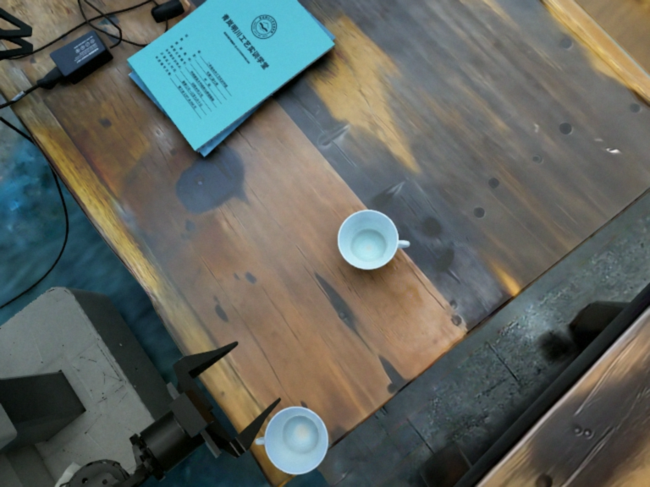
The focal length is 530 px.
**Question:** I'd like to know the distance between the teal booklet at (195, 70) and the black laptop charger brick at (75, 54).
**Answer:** Straight line: 21.8 centimetres.

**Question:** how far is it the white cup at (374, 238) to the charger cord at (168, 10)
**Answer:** That's roughly 54.9 centimetres.

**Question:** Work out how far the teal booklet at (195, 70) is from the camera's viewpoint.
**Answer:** Approximately 89.6 centimetres.

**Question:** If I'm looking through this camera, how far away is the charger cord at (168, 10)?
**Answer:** Its depth is about 93.3 centimetres.

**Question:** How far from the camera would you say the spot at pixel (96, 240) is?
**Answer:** That's 161.7 centimetres.

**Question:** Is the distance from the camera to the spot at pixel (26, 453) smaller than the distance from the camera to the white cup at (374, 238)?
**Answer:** nope

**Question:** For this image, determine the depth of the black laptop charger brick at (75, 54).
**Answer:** 91.7 centimetres from the camera.

